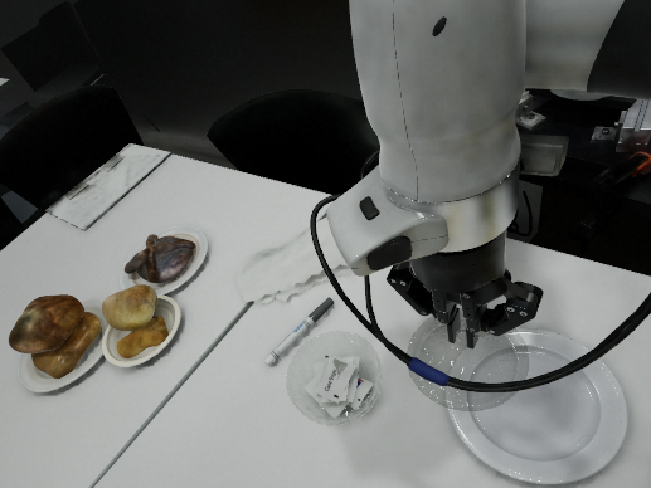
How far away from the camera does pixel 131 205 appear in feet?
3.501

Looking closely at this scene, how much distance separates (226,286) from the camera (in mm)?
790

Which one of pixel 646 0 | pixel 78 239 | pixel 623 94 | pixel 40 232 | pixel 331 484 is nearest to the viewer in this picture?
pixel 646 0

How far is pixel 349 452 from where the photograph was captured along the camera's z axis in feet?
1.736

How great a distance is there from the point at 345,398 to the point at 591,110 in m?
0.668

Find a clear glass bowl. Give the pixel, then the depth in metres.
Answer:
[368, 361], 0.587 metres

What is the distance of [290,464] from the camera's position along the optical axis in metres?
0.537

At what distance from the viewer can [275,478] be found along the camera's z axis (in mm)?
530

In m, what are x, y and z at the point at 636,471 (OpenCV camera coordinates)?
(0.317, 0.233, 0.441)

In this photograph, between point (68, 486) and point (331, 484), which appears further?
point (68, 486)

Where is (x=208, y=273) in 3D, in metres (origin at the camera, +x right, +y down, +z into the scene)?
(-0.219, 0.057, 0.826)

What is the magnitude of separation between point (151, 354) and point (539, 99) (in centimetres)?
81.8

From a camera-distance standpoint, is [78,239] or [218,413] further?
[78,239]

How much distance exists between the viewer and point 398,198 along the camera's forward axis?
288mm

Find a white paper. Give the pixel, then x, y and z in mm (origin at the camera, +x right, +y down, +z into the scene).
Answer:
(267,279), at (-101, 64, 764)

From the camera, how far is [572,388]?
51.2 centimetres

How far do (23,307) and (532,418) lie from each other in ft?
3.158

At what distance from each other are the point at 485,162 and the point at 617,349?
0.417m

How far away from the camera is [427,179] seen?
0.264 meters
